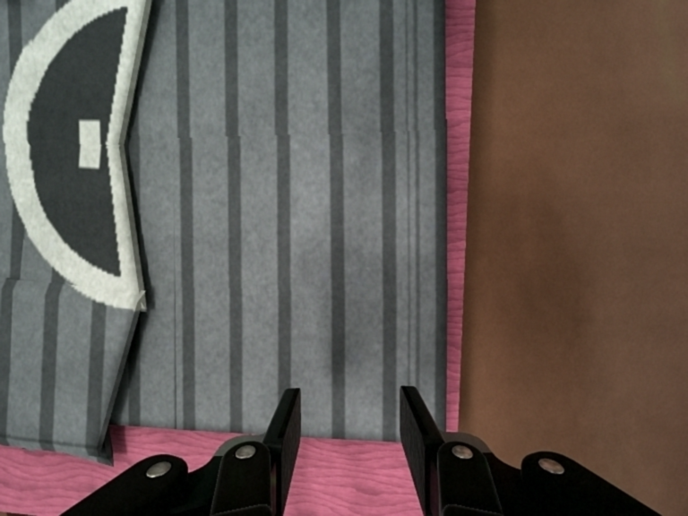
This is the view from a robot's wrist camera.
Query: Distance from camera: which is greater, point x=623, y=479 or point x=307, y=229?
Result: point x=623, y=479
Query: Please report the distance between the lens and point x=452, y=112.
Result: 5.9 in
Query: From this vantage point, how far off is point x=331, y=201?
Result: 6.0 in
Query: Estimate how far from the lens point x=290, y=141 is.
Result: 6.0 in
